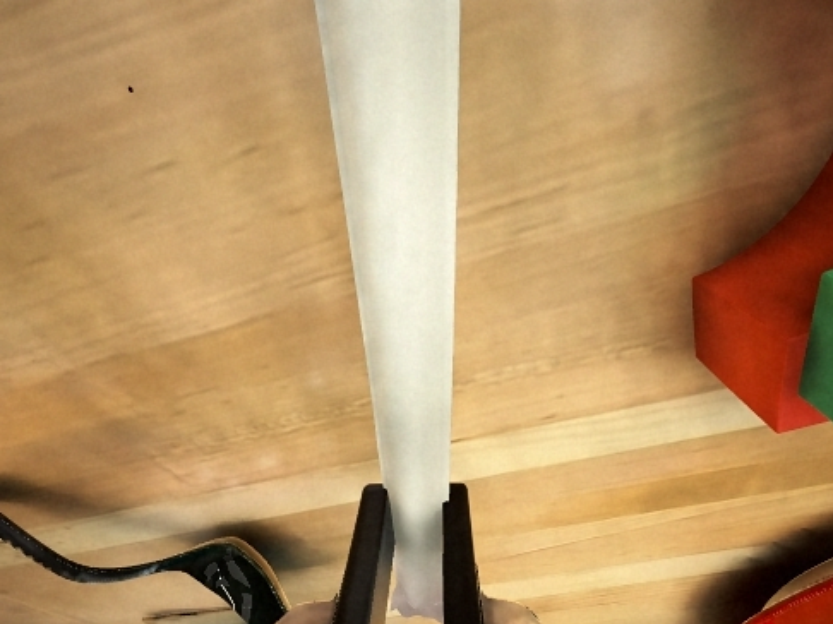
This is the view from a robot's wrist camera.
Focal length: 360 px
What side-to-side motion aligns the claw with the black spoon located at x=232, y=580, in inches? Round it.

left 4 inches

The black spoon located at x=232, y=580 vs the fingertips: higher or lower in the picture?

lower

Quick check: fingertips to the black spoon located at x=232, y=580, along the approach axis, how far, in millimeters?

roughly 49 millimeters

